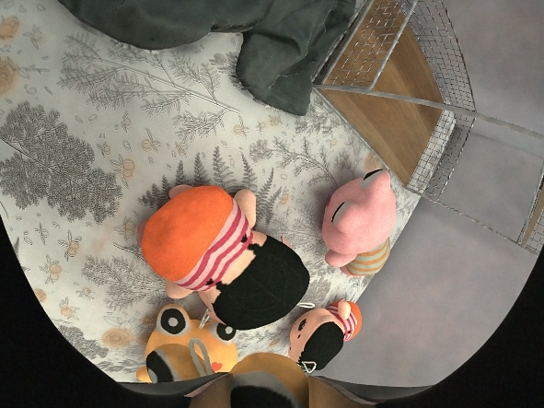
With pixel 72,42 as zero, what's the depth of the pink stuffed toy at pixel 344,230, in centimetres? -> 15.6cm
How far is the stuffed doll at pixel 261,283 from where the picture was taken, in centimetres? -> 23.9cm
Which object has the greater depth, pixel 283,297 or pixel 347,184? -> Pixel 347,184
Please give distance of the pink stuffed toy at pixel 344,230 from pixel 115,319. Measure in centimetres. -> 28.8cm
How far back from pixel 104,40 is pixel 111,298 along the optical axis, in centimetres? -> 9.6cm
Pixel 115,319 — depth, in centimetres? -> 26.6cm
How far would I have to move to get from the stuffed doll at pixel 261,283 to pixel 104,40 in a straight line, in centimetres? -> 24.6cm
